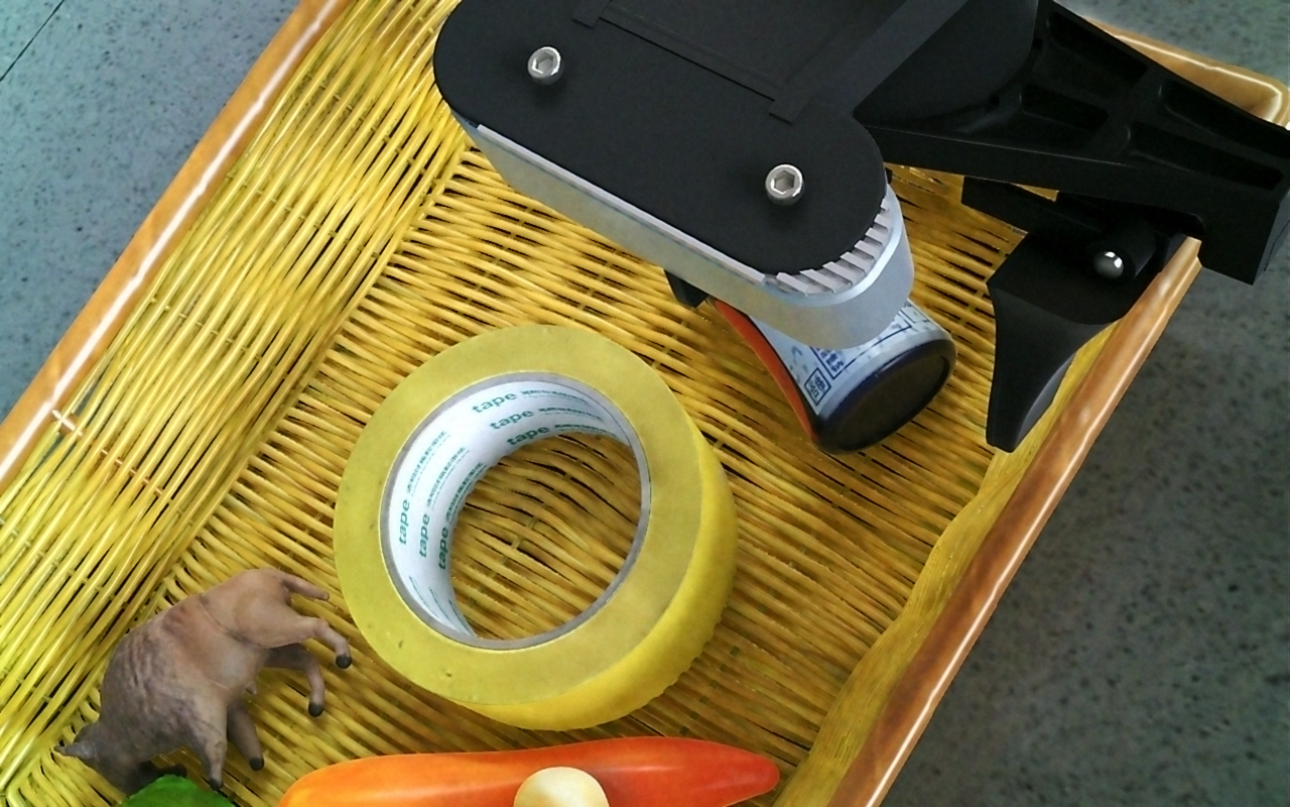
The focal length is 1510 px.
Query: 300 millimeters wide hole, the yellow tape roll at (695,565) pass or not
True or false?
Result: True
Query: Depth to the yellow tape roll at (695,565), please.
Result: 403 millimeters
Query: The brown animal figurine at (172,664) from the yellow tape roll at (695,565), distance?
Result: 164 millimeters
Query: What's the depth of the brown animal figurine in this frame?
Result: 448 millimeters
